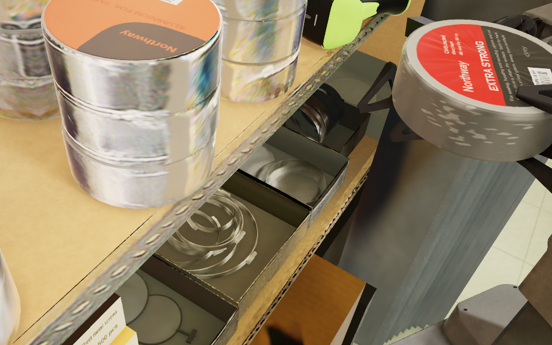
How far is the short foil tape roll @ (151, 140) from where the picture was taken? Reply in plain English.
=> About 16.0 in.
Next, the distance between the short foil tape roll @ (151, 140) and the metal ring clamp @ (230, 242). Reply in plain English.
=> Around 24.7 in.
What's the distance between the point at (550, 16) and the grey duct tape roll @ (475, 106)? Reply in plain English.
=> It's about 16.3 in.
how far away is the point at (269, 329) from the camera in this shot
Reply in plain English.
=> It's roughly 43.4 in from the lens.
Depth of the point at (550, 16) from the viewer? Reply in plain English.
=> 28.2 in.
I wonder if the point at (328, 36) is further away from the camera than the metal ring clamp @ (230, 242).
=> No.
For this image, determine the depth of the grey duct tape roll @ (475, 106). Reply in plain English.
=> Approximately 16.0 in.
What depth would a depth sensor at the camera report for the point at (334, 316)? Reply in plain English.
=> The camera is 45.0 in from the point at (334, 316).
